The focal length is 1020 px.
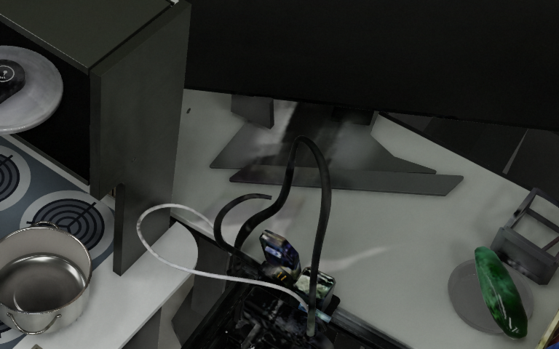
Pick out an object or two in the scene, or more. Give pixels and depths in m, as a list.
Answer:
- silver pot (55,273): 1.220 m

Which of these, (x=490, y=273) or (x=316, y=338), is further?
(x=490, y=273)

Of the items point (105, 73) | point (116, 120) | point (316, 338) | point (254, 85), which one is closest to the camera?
point (105, 73)

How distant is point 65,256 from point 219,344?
0.702 feet

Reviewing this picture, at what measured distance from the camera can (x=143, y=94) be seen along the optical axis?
1019 mm

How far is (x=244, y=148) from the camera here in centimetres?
144.3

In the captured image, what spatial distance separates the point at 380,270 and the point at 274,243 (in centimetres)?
18.5

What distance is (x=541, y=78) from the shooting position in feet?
4.48

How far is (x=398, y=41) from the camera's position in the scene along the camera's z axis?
1318 millimetres

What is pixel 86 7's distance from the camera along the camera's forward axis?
3.219 feet

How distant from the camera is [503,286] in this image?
128.3 centimetres

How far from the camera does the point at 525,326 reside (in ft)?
4.16

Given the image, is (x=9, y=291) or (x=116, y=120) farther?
(x=9, y=291)

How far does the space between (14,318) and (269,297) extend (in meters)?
0.29

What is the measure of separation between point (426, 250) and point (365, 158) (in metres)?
0.17

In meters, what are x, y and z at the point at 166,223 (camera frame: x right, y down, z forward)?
(-0.140, 0.061, 1.267)

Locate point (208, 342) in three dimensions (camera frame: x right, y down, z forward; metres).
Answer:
(-0.086, 0.204, 1.243)

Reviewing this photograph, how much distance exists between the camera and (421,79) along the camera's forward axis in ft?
4.52
